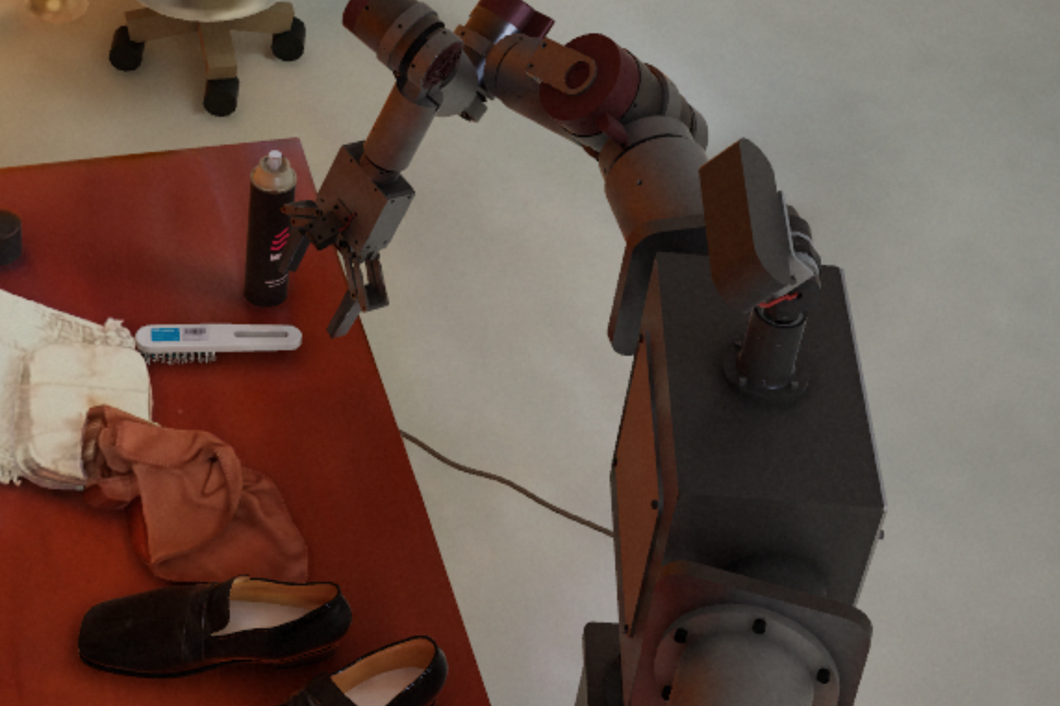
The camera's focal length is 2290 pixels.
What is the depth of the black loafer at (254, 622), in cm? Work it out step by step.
Actual size ~ 26.1 cm
Edges: (78, 637), (351, 614)
Size in the image = sqrt((351 - 78)**2 + (637 - 614)**2) = 274 px
Distance from the camera = focal length * actual size / size in the image = 2290 * 26.1 / 274 = 218.1 cm
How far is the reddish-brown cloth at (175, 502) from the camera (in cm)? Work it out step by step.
Actual size ~ 22.4 cm
Edges: (87, 478), (301, 537)
Size in the image = sqrt((301 - 87)**2 + (537 - 478)**2) = 222 px
Distance from the camera = focal length * actual size / size in the image = 2290 * 22.4 / 222 = 231.1 cm
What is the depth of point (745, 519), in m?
1.740
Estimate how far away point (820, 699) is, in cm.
170.2
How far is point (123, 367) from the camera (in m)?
2.438
